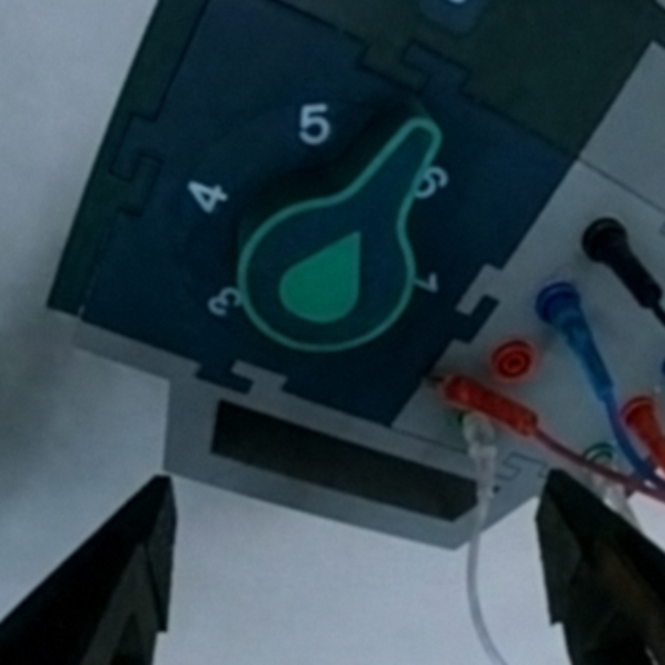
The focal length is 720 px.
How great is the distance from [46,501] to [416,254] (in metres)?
0.264

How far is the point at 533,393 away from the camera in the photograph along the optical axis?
8.76 inches

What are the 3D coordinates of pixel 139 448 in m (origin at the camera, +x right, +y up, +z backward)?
(-0.093, -0.057, -0.338)

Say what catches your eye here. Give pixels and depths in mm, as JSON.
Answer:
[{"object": "white wire", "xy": [481, 628], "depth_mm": 175}, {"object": "black wire", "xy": [658, 310], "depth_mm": 156}, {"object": "red wire", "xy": [607, 473], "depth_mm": 154}]

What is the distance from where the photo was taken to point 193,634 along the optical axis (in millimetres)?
439

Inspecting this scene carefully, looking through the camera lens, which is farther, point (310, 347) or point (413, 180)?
point (310, 347)

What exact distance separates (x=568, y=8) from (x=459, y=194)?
0.181 feet

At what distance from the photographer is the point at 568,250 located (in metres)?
0.193

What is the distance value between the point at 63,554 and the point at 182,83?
316mm

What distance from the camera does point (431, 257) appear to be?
19.1cm

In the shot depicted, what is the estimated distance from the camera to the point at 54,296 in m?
0.186

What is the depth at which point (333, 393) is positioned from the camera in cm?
21.5

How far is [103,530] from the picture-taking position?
0.360 feet

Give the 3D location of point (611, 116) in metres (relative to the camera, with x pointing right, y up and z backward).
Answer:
(0.072, 0.055, -0.171)

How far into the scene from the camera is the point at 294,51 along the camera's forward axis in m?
0.156
